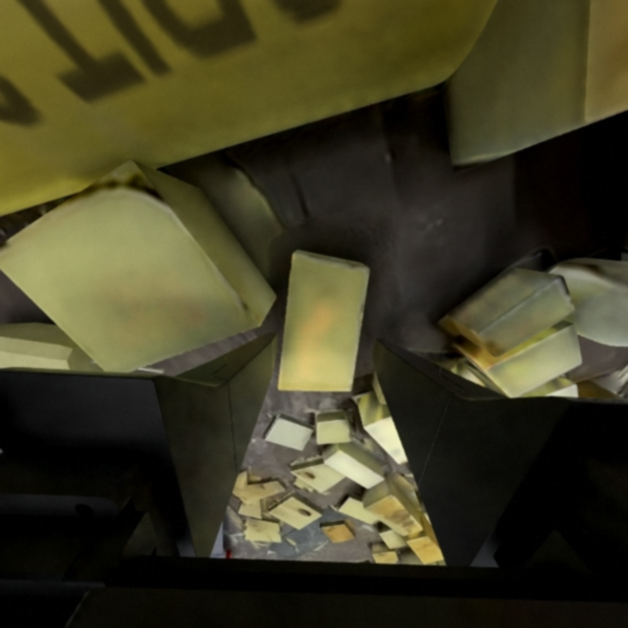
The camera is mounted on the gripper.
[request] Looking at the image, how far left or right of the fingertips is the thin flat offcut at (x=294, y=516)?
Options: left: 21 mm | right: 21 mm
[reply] left: 21 mm
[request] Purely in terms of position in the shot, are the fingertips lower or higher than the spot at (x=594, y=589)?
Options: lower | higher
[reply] higher
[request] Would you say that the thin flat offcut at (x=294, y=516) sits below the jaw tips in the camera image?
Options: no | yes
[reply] yes
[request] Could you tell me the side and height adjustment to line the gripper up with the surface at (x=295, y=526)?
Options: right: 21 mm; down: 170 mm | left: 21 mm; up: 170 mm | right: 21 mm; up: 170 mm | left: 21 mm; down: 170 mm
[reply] left: 21 mm; down: 170 mm
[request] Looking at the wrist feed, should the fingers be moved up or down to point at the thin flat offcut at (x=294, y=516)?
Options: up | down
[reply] down
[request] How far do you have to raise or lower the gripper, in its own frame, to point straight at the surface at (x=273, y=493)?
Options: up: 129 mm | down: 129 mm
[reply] down: 129 mm
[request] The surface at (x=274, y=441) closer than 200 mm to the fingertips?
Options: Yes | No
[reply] Yes
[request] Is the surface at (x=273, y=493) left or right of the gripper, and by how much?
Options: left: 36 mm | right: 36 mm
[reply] left: 36 mm
